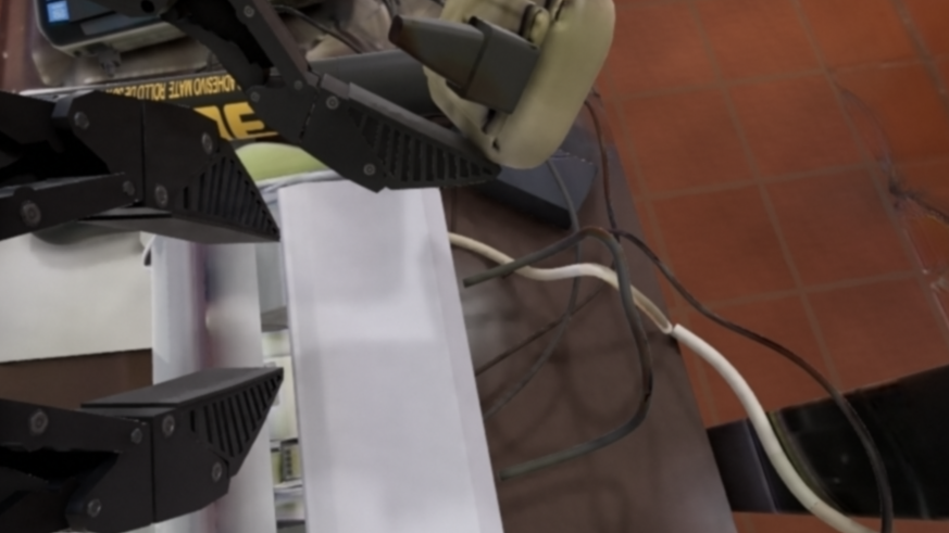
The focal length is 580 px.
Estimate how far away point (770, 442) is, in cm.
37.7
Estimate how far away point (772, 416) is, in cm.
40.9
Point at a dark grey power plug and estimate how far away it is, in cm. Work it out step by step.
Pixel: (478, 72)
Endpoints: (391, 23), (527, 83)
Apparent size = √((527 − 391)² + (83 − 23)²) = 149 px
True size ≈ 5.1 cm
Distance from the camera = focal length × true size ÷ apparent size = 580 × 5.1 ÷ 149 = 19.9 cm
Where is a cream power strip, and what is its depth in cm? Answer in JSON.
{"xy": [562, 67], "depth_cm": 20.2}
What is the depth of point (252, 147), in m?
0.337
